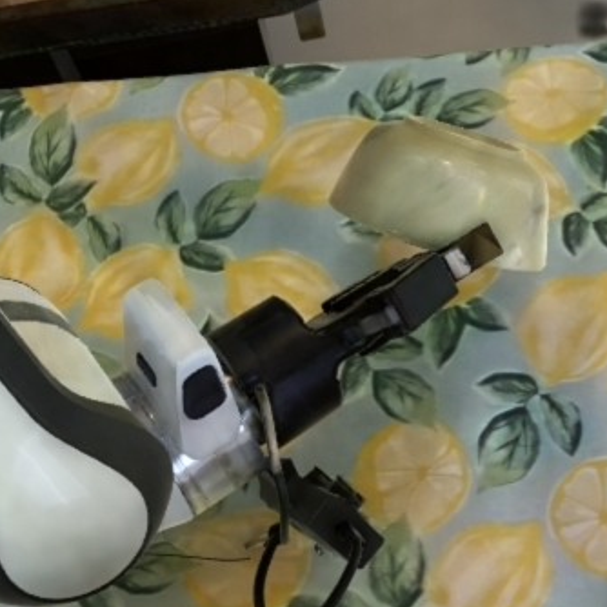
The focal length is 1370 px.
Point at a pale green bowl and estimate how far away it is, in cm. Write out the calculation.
Pixel: (409, 195)
Endpoints: (349, 161), (546, 217)
Span in pixels = √((546 - 349)² + (217 - 161)²) = 205 px
Physical span ≈ 12.7 cm
Depth = focal length · physical span / span in pixels = 1370 · 12.7 / 205 = 84.9 cm
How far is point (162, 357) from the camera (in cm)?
68.1
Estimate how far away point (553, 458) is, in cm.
86.2
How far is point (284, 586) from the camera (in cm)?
82.7
